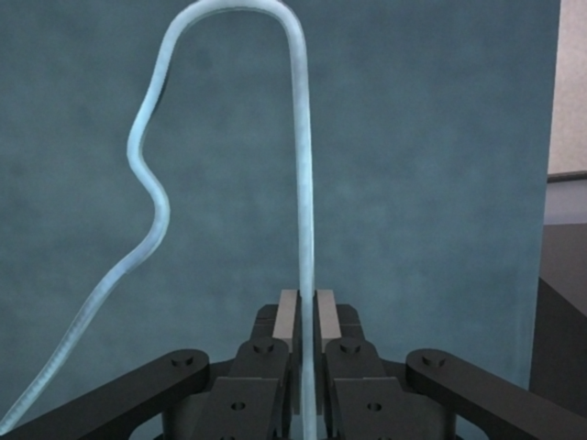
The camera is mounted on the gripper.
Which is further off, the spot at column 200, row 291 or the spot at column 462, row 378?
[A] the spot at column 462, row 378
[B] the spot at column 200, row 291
[B] the spot at column 200, row 291
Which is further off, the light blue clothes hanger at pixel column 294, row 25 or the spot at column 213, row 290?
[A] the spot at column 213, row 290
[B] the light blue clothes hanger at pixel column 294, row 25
[A] the spot at column 213, row 290
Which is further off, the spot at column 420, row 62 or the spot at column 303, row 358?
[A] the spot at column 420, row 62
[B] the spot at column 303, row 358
[A] the spot at column 420, row 62
